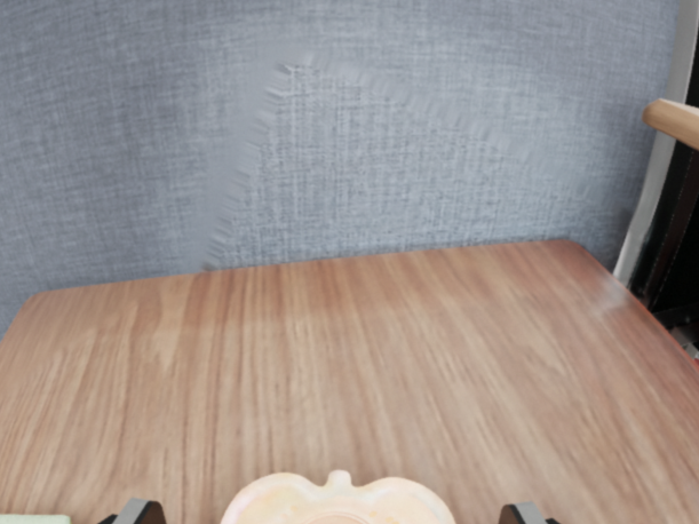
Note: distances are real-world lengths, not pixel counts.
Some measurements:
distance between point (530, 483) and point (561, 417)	0.037 m
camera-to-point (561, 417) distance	0.157 m
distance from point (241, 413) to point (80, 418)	0.075 m
